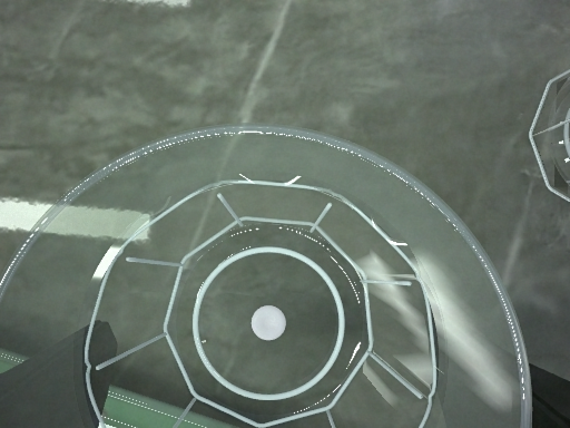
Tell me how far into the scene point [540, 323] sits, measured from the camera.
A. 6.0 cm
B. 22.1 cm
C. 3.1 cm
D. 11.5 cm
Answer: B. 22.1 cm
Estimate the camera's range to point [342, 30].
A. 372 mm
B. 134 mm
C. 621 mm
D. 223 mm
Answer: D. 223 mm
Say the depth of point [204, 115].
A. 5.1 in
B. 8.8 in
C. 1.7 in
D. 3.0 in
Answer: B. 8.8 in
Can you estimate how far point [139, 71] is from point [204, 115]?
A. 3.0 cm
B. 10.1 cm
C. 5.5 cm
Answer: A. 3.0 cm
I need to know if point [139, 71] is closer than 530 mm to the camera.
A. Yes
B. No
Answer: A. Yes
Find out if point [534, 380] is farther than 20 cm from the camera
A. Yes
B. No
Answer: B. No
